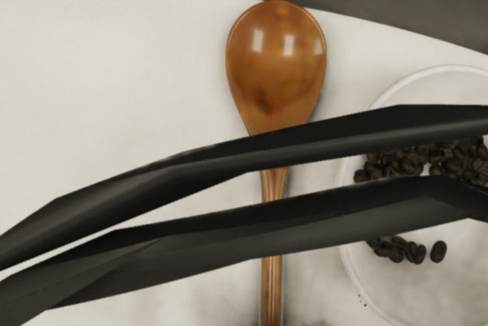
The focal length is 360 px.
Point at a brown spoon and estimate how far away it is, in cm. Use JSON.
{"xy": [284, 54], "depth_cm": 17.7}
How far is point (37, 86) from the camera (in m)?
0.18
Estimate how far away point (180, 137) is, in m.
0.18
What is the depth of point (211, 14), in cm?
18.5
